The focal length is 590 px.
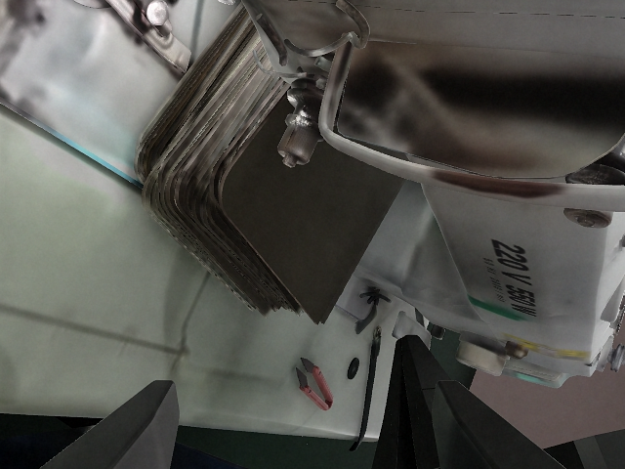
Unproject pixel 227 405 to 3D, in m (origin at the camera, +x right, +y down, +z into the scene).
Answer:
(-0.064, 0.129, 0.447)

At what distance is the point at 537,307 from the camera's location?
1.107 feet

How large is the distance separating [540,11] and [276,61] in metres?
0.111

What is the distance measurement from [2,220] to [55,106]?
54mm

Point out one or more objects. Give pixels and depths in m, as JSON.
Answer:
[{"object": "silver edge guide", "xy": [153, 32], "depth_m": 0.289}, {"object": "long black strip", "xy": [372, 369], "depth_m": 0.676}, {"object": "pink thread snips", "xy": [304, 385], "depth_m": 0.535}]

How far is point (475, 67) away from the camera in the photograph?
0.156 meters

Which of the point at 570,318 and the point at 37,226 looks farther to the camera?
the point at 570,318

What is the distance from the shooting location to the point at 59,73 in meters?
0.257

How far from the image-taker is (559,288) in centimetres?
30.1

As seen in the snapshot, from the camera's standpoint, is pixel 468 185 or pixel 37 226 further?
pixel 37 226

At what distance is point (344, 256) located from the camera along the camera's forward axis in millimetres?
351

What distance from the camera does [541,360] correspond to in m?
0.508

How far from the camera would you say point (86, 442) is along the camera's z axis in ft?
0.302

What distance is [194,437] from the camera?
5.775 ft

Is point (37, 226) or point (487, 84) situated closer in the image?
point (487, 84)

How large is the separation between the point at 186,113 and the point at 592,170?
0.208 meters

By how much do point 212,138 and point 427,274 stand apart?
0.820 ft

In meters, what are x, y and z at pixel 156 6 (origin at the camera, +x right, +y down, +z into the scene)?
(-0.072, -0.106, 0.276)
